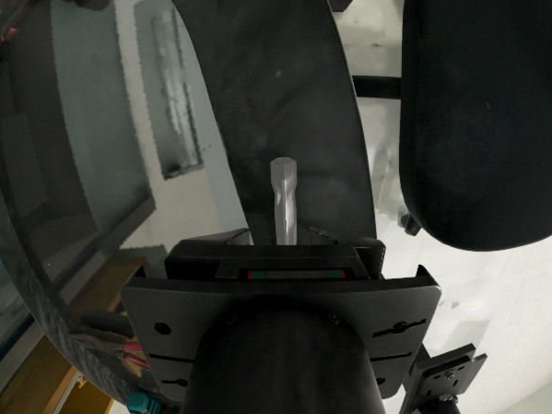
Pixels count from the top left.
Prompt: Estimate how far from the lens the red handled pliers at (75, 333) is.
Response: 9.1 in, roughly.

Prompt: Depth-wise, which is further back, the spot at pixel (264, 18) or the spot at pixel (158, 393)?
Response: The spot at pixel (158, 393) is further away.

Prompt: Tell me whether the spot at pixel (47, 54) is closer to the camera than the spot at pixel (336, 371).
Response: no

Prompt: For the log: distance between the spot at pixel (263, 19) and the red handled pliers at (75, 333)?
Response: About 13.7 in.

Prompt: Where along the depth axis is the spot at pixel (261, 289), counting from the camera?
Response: The depth is 2.9 in.

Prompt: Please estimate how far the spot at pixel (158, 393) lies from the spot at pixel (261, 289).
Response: I get 13.1 in.

